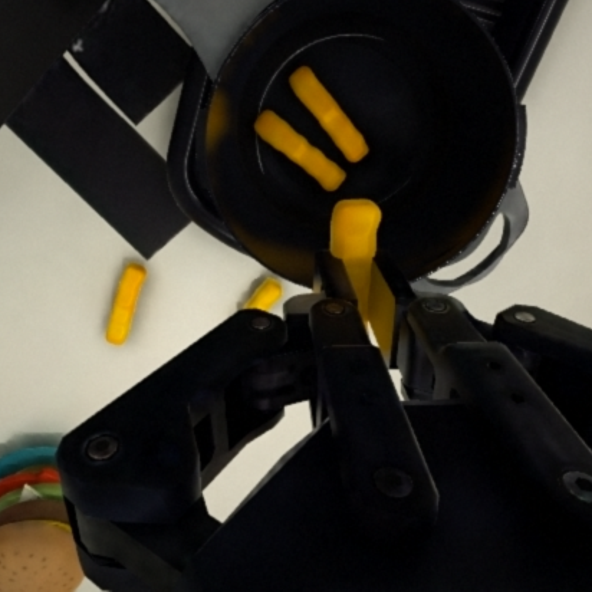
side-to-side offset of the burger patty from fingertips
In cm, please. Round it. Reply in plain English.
Maybe 15cm left.

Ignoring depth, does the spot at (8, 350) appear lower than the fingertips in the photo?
Yes.

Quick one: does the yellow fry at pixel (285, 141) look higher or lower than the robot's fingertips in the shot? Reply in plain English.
In the shot, the yellow fry at pixel (285, 141) appears higher than the robot's fingertips.

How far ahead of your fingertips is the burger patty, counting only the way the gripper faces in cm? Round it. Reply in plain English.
8cm from the fingertips.

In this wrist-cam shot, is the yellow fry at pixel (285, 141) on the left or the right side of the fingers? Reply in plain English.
Left, that's it.

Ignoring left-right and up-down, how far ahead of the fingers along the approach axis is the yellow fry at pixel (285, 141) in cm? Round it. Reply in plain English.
The yellow fry at pixel (285, 141): 11cm.

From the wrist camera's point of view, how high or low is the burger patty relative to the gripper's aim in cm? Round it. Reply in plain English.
It's 20cm down.

